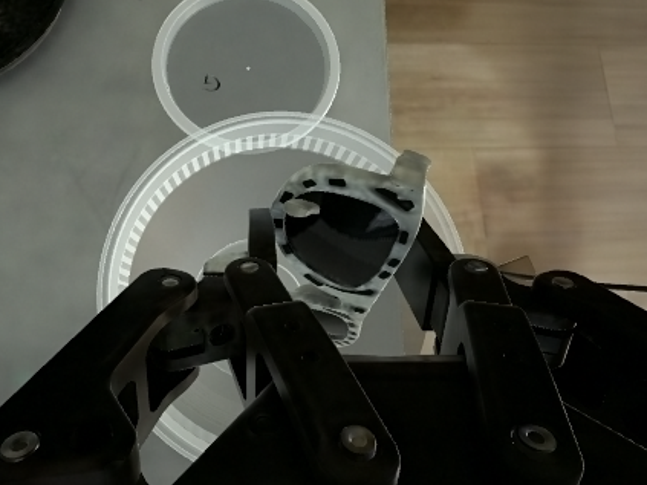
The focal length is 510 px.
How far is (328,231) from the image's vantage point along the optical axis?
15.4 centimetres

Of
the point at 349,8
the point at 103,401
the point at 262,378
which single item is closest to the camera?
the point at 103,401

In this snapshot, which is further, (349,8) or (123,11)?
(349,8)

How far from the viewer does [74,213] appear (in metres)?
0.281

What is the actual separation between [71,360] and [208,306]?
0.034 m

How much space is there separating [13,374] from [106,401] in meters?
0.229

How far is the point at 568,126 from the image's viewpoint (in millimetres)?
1077

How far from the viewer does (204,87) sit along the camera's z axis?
0.308m

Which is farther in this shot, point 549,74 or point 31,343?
point 549,74

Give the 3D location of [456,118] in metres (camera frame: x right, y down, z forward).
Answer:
(0.261, -0.247, 1.035)

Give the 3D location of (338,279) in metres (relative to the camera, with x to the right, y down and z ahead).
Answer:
(0.005, 0.012, 0.172)

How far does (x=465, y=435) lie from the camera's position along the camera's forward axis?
3.30 inches

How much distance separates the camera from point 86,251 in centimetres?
27.8

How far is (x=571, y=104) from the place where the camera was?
1088 millimetres

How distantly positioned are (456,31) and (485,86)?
0.434ft

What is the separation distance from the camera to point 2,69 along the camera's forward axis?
27.7cm

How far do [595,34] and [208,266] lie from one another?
1254mm

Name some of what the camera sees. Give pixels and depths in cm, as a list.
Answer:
- sunglasses [340,202]: 14.6 cm
